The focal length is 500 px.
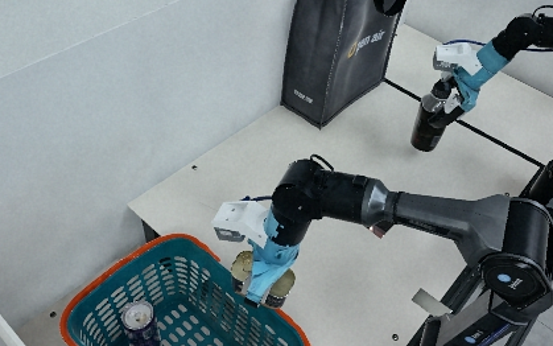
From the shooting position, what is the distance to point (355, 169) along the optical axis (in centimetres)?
117.3

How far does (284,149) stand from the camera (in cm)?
120.1

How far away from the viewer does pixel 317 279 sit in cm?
96.6

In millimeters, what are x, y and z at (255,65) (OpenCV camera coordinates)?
(-47, -243, 1136)

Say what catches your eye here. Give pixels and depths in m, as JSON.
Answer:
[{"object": "purple can", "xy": [144, 316], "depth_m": 0.881}, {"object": "black capped bottle", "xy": [428, 132], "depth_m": 1.116}, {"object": "gray bag", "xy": [351, 49], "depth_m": 1.158}]

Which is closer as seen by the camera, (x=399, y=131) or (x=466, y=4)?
(x=399, y=131)

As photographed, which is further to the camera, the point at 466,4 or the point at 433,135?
the point at 466,4

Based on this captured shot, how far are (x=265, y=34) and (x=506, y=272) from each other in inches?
30.23

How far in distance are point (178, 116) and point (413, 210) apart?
2.024 ft

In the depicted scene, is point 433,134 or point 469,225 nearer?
point 469,225

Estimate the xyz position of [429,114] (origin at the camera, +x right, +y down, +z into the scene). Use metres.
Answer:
(0.333, -0.128, 1.082)

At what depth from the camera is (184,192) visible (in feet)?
3.582

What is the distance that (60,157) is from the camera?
0.854 metres

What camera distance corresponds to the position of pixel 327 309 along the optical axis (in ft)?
3.030

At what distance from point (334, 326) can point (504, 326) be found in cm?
36.1

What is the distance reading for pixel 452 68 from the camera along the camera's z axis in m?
1.004

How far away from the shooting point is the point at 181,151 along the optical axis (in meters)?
1.105

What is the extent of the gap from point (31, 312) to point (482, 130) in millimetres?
1140
